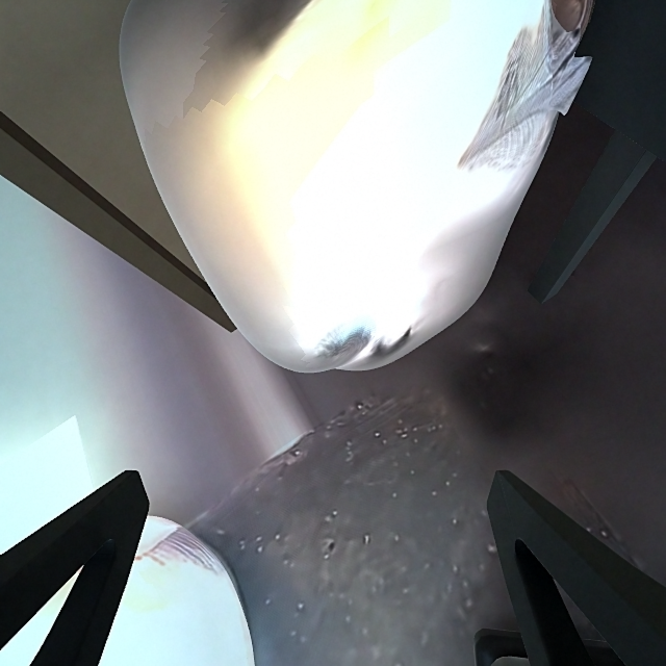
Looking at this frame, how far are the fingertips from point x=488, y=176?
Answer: approx 0.416 m
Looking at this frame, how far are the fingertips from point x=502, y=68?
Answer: approx 0.362 m
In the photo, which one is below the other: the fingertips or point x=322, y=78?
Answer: the fingertips
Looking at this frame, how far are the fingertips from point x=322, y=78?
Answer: approx 0.262 m
